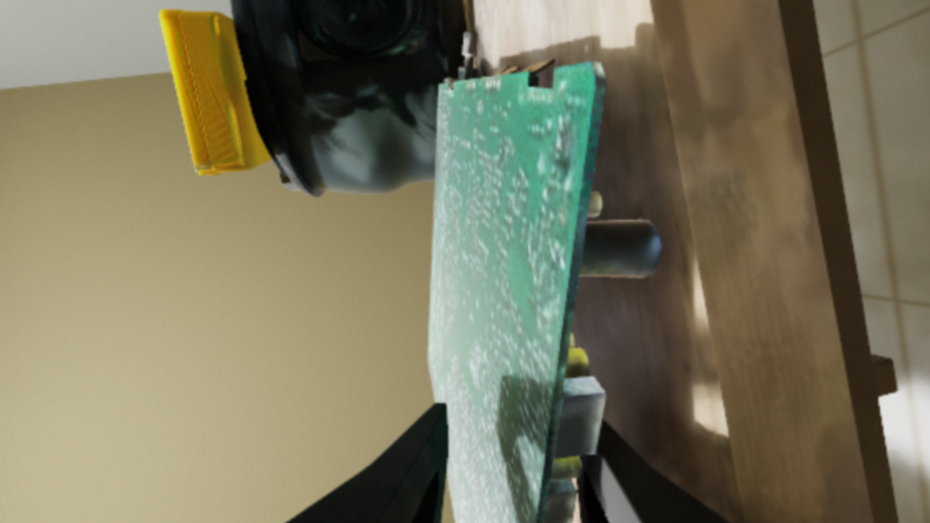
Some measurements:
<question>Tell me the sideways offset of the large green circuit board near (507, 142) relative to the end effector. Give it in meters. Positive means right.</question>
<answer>-0.001</answer>
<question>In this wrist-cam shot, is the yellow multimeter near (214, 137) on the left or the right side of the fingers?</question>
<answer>left</answer>
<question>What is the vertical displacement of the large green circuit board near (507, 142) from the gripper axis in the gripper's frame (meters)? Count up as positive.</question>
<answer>+0.066</answer>
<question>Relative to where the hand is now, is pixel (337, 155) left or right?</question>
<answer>left</answer>
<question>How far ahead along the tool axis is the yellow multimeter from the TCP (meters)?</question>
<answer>0.124</answer>
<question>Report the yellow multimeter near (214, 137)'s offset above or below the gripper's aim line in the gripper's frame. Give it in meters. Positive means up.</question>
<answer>+0.055</answer>
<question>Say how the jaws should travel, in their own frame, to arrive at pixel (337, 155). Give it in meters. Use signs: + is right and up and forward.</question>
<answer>[-0.097, +0.042, +0.158]</answer>
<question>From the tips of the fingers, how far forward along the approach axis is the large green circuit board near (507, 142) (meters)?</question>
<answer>0.014</answer>
